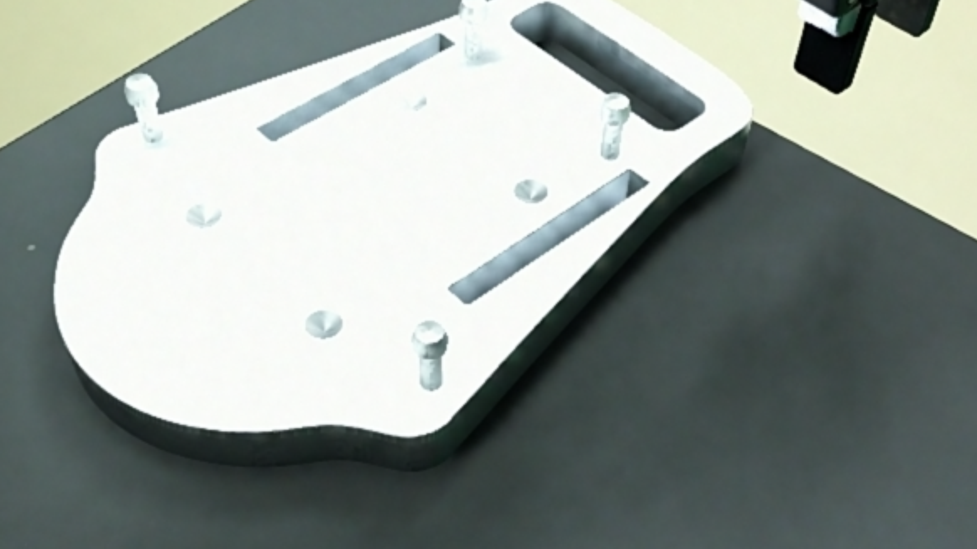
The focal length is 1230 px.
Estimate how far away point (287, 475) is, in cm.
40.8
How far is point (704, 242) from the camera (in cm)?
48.4
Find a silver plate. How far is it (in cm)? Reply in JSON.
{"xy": [341, 264], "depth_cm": 43.8}
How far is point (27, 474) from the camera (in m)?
0.402
